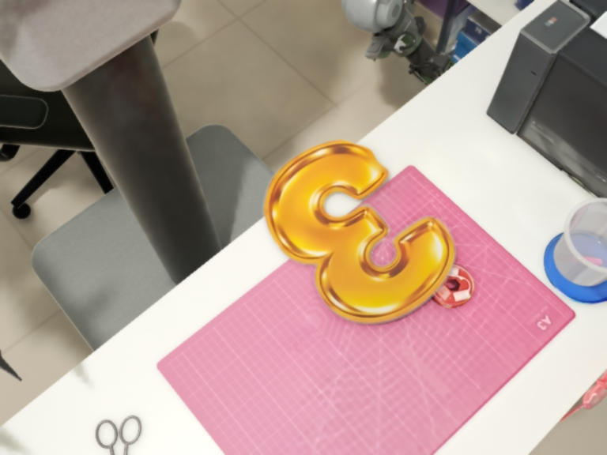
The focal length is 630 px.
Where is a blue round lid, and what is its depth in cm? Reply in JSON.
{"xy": [594, 298], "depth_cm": 82.6}
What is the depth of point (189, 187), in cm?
104.8
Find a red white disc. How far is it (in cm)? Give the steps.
Pixel: (455, 296)
Edges: (444, 307), (468, 271)
Size in the image = √((468 − 444)² + (307 − 271)²) = 43 px
True size ≈ 5.7 cm
Distance = focal length × true size ÷ size in the image = 630 × 5.7 ÷ 43 = 83.5 cm
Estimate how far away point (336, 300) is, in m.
0.822
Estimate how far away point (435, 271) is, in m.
0.826
